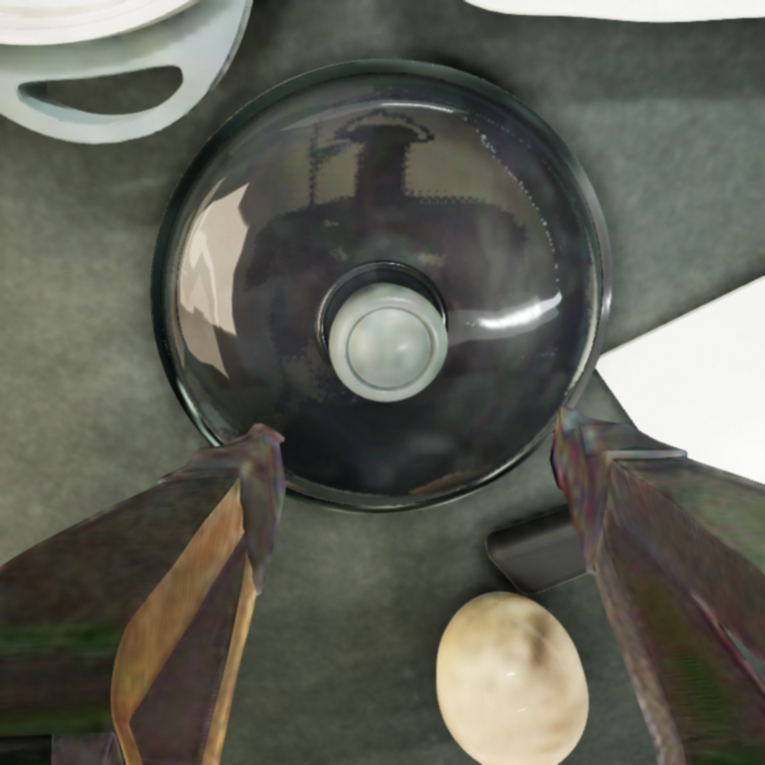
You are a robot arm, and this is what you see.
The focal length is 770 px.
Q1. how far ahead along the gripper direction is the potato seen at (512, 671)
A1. 8 mm

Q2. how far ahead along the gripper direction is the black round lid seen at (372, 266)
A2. 45 mm

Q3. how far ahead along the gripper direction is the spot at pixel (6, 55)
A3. 20 mm

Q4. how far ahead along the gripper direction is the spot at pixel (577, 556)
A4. 37 mm

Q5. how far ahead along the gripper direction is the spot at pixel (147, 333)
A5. 59 mm

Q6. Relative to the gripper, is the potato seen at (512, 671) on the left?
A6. No

